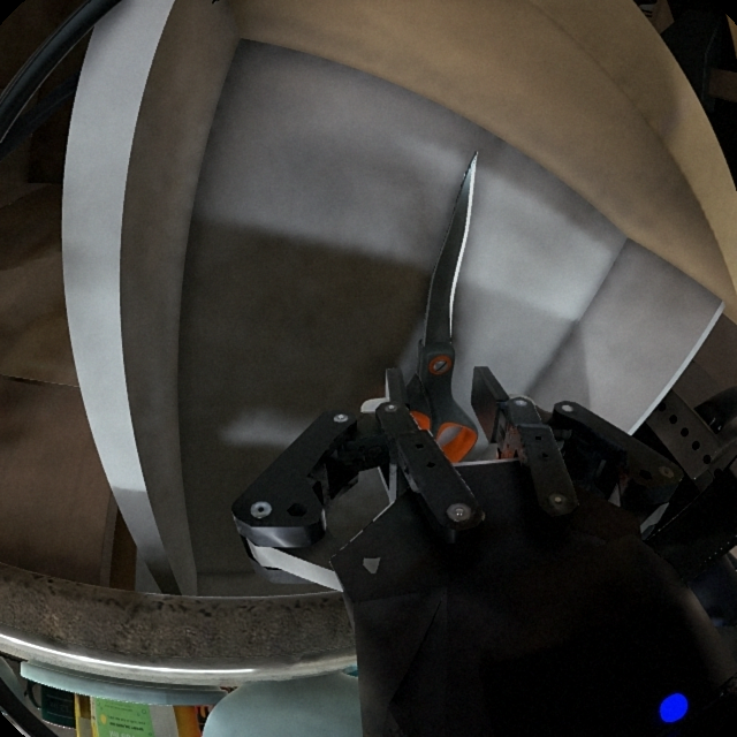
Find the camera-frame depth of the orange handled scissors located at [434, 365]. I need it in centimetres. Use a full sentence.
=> The distance from the camera to the orange handled scissors located at [434, 365] is 17.2 centimeters.
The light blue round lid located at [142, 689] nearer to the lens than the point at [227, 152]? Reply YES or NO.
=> NO
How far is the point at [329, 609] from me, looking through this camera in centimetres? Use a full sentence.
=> The photo places the point at [329, 609] at a depth of 10.7 centimeters.
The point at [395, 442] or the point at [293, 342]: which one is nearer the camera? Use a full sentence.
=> The point at [395, 442] and the point at [293, 342] differ in depth, and the closer of them is the point at [395, 442].
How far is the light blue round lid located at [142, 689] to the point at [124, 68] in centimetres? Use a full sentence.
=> In the real scene, the light blue round lid located at [142, 689] and the point at [124, 68] are separated by 28.7 centimeters, point to point.
